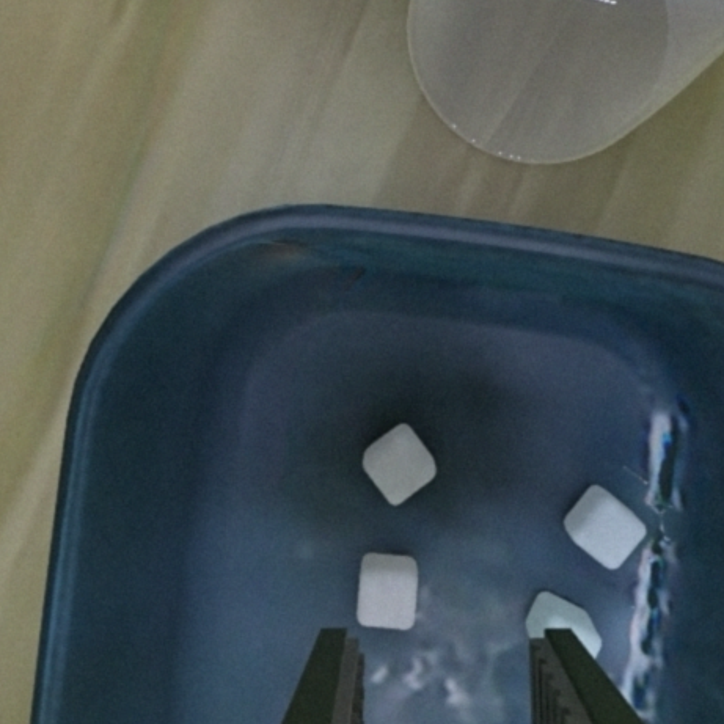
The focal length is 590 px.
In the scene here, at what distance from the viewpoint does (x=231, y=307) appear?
0.16 meters

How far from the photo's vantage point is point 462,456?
181 millimetres

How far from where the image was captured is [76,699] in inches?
5.43

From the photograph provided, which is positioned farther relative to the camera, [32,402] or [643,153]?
[32,402]

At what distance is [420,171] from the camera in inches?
6.71

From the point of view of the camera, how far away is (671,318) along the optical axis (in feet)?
0.48

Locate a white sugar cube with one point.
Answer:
[396,456]

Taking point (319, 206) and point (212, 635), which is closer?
point (319, 206)

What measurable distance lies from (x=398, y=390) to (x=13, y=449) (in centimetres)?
11.9

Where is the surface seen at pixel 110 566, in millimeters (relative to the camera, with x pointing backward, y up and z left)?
(-141, -43, 54)

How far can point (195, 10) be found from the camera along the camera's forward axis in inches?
6.56

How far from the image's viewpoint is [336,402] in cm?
18.0

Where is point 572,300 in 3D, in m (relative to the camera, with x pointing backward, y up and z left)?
(-0.164, 0.018, -0.061)

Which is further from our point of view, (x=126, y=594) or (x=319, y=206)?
(x=126, y=594)

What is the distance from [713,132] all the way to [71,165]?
0.20 m

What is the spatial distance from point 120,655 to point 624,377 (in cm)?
14.9

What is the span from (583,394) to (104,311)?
14.7 cm

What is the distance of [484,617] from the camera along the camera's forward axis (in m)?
0.19
